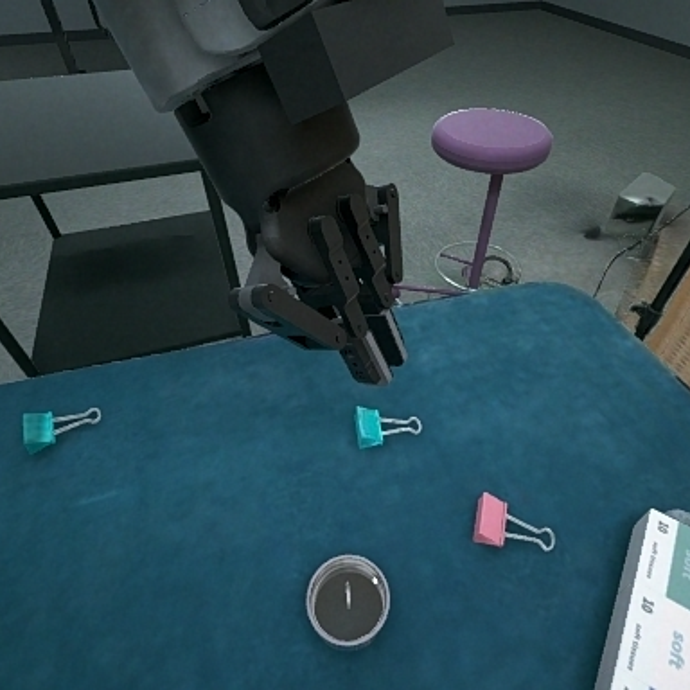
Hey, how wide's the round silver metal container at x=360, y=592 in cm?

5.0

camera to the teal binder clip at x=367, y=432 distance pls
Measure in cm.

38.1

